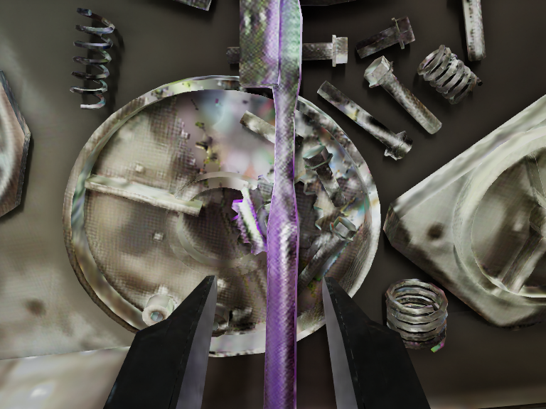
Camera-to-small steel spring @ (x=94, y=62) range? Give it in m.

about 0.135 meters

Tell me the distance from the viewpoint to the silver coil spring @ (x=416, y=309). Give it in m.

about 0.157 meters

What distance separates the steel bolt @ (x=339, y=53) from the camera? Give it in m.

about 0.134 meters

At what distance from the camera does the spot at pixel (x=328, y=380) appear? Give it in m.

about 0.160 meters

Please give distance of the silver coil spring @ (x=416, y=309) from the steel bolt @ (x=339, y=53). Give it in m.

about 0.094 meters

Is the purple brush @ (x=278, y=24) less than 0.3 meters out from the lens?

yes

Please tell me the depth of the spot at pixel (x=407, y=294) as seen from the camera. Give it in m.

about 0.181 meters

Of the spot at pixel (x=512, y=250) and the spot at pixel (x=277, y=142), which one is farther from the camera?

the spot at pixel (x=512, y=250)

